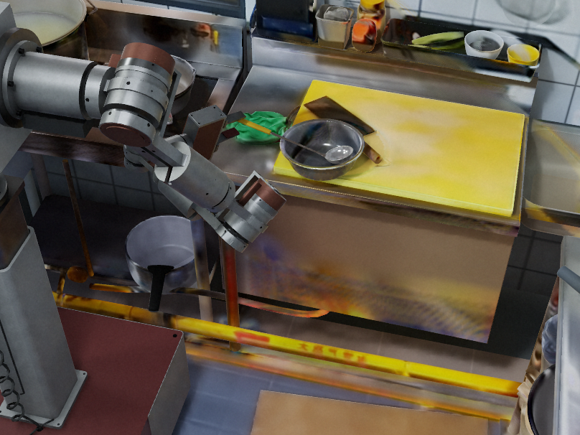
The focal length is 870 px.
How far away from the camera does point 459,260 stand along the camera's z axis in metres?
2.28

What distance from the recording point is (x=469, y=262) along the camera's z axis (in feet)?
7.48

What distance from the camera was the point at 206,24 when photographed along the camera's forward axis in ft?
8.15

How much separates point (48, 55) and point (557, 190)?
4.827ft

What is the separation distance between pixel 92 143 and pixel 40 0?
49.8 cm

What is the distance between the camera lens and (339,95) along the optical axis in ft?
7.97

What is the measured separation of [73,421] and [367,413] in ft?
2.88

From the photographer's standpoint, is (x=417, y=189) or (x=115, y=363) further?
(x=115, y=363)

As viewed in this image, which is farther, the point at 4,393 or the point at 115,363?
the point at 115,363

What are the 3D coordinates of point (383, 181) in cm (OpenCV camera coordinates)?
(23.5, -9.1, 217.0)

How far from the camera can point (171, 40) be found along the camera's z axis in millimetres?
2543

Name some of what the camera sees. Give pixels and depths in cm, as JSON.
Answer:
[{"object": "yellow cutting board", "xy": [446, 156], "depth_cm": 224.1}, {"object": "grey tub", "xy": [337, 33], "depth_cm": 234.1}]

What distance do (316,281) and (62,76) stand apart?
1.18m

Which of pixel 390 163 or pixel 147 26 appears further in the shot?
pixel 147 26

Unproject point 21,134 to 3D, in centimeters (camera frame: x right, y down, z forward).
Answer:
(-50.9, -15.7, 166.3)

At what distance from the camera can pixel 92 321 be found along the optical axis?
2480mm

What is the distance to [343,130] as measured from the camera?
2.23 metres

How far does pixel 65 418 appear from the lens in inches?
88.24
